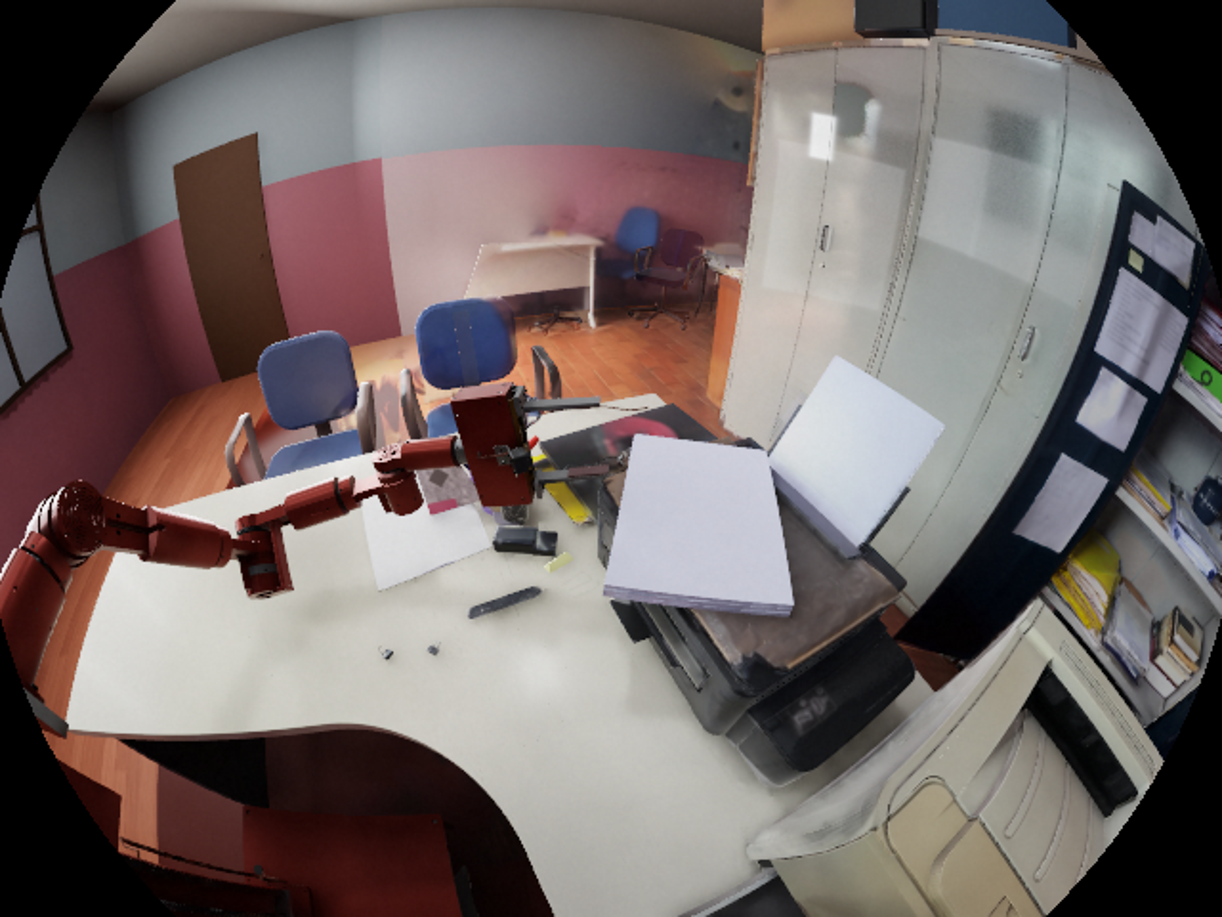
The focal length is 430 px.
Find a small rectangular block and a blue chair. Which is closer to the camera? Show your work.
Small rectangular block: at (524, 543), depth: about 70.1 cm
Blue chair: at (296, 400), depth: about 139.6 cm
Comparison: 70.1 < 139.6
Closer to the camera: small rectangular block
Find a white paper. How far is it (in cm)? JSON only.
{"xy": [884, 446], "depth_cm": 53.9}
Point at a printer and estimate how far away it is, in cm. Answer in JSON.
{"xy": [785, 726], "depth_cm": 39.3}
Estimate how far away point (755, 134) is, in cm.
152.1
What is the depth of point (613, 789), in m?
0.42
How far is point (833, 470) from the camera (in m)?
0.60
